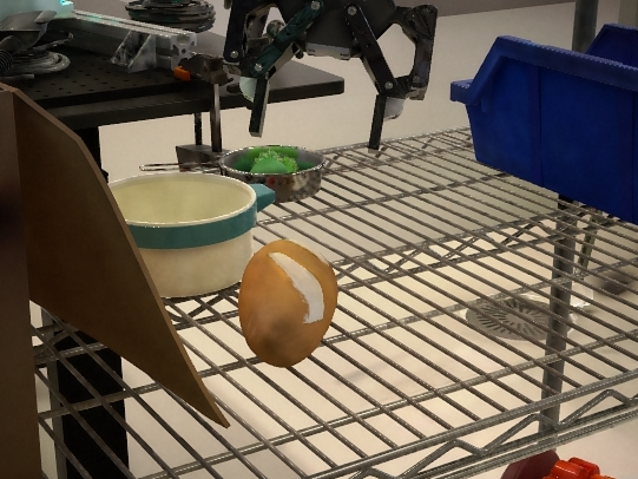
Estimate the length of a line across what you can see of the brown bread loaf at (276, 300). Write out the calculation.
Actual size ~ 6.3 cm
Endpoints: (239, 288), (332, 319)
Size in pixels = sqrt((332 - 239)**2 + (319 - 288)**2) = 98 px
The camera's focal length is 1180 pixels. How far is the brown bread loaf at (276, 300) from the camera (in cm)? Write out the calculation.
Distance = focal length * actual size / size in pixels = 1180 * 6.3 / 98 = 75.9 cm
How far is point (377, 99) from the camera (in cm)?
80.6
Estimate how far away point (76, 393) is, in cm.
141.6
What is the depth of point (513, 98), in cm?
108.6
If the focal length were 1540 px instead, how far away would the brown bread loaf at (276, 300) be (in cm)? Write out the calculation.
Distance = focal length * actual size / size in pixels = 1540 * 6.3 / 98 = 99.0 cm
